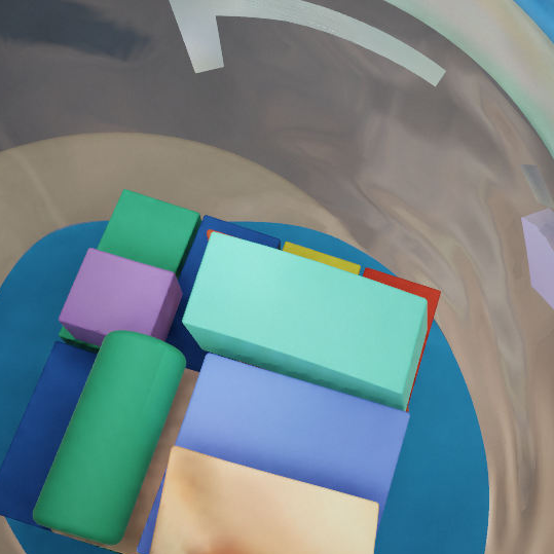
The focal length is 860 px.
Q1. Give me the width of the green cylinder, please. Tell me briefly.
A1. About 31 mm across.

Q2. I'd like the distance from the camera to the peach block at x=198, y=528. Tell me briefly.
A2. Approximately 282 mm.

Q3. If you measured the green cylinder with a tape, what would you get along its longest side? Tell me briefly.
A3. I'd guess 72 mm.

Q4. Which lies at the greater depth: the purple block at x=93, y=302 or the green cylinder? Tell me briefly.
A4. The purple block, by depth.

